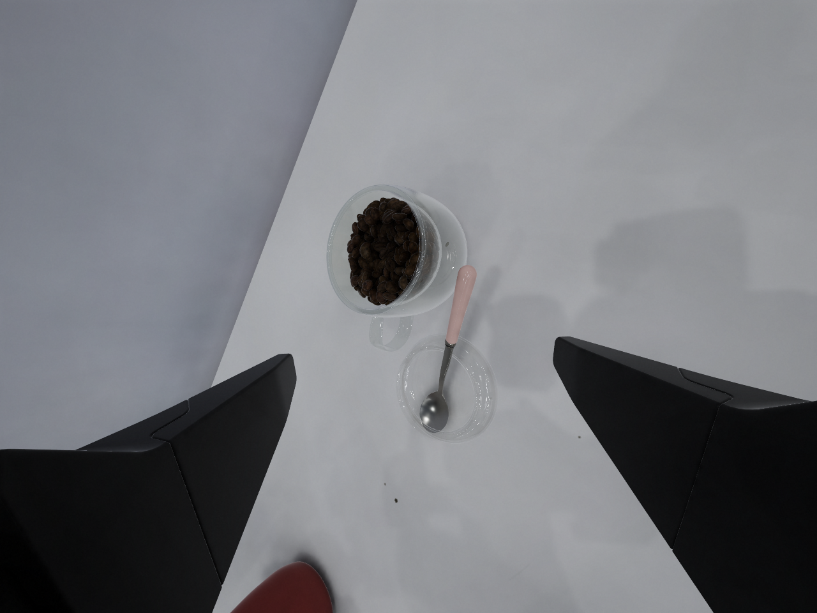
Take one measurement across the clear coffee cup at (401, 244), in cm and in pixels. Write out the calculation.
Physical size ≈ 9.8 cm
Opposite edges: (345, 304), (441, 203)
Size in pixels = √((441 − 345)² + (304 − 203)²) = 139 px
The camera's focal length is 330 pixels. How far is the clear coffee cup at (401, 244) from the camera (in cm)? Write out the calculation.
Distance from the camera = focal length × physical size / size in pixels = 330 × 9.8 / 139 = 23.3 cm
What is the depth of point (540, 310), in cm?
23.7
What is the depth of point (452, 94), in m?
0.28
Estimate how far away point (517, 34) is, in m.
0.24
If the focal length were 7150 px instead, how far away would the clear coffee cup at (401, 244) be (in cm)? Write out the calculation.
Distance from the camera = focal length × physical size / size in pixels = 7150 × 9.8 / 139 = 504.1 cm
